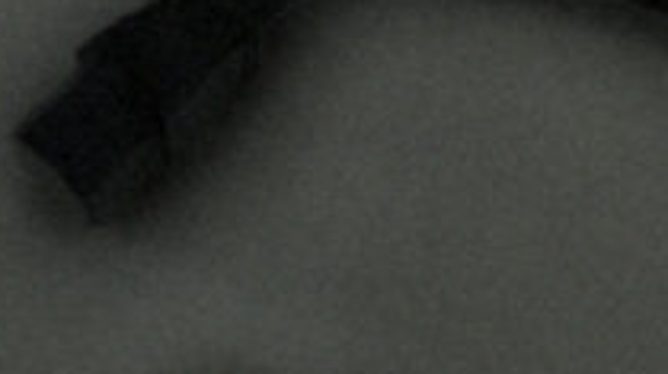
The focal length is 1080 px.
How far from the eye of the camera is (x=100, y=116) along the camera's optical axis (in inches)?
6.80

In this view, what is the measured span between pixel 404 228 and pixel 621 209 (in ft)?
0.126

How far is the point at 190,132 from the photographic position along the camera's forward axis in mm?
188

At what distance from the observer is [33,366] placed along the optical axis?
0.588 feet

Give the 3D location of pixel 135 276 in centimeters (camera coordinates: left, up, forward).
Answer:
(3.4, -1.5, 18.5)

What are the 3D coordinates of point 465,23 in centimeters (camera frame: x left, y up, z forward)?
(-2.5, 3.1, 20.6)

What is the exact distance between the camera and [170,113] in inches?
6.90

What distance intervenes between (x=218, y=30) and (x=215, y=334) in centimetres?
5.2

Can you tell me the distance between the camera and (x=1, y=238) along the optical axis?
0.187m

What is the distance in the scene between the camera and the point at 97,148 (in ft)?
0.561

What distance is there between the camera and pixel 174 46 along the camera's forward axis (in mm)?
180

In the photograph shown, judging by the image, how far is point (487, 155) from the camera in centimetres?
19.7
